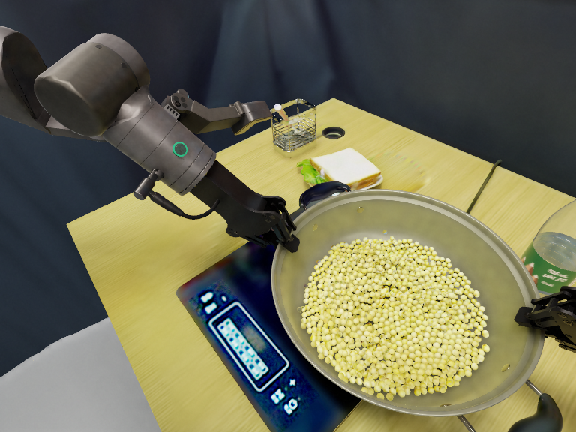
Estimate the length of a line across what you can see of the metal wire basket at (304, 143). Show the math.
Physical span: about 10.9 cm
Opposite edges: (272, 129), (315, 128)
Apparent span = sqrt((315 - 272)^2 + (129 - 128)^2) = 43 px
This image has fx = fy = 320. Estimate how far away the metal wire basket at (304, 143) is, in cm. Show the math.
Depth = focal length * physical span / apparent span = 320 * 10.9 / 43 = 81.1 cm
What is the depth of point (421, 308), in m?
0.401
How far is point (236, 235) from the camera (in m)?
0.391
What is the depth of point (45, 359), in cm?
124.4
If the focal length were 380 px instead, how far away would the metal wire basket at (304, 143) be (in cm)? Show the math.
Depth = focal length * physical span / apparent span = 380 * 10.9 / 43 = 96.3 cm
